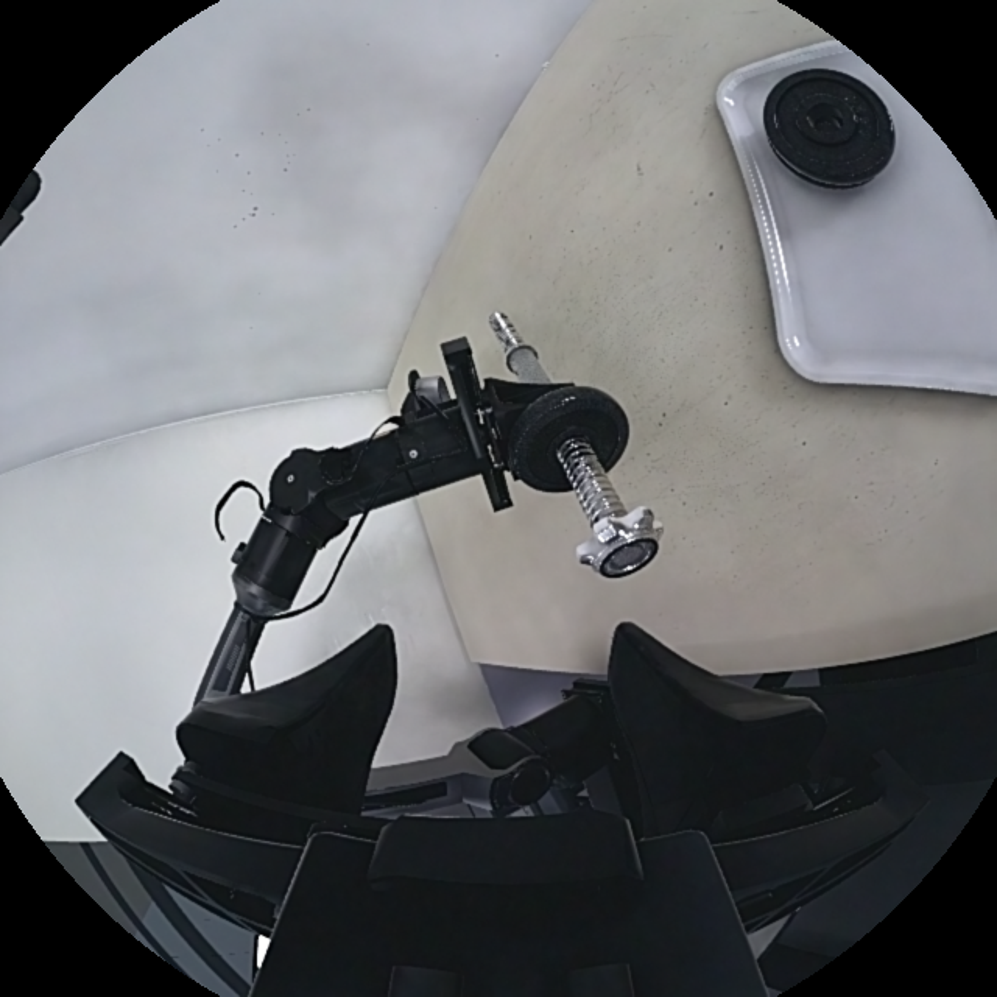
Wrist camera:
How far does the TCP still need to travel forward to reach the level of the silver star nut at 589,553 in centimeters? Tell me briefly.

Around 10.1 cm to go.

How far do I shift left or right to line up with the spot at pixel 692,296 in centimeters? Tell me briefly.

Around 15.4 cm right.

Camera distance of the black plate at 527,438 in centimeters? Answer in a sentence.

I'd estimate 26.2 cm.

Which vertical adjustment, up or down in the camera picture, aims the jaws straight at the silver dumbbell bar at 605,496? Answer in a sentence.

That's a move up.

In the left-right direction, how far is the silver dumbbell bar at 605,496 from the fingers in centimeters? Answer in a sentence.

My estimate is 6.2 cm right.

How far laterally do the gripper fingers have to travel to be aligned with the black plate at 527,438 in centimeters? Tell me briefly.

Something like 1.6 cm right.

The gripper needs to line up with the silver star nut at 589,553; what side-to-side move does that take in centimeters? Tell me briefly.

Approximately 4.8 cm right.

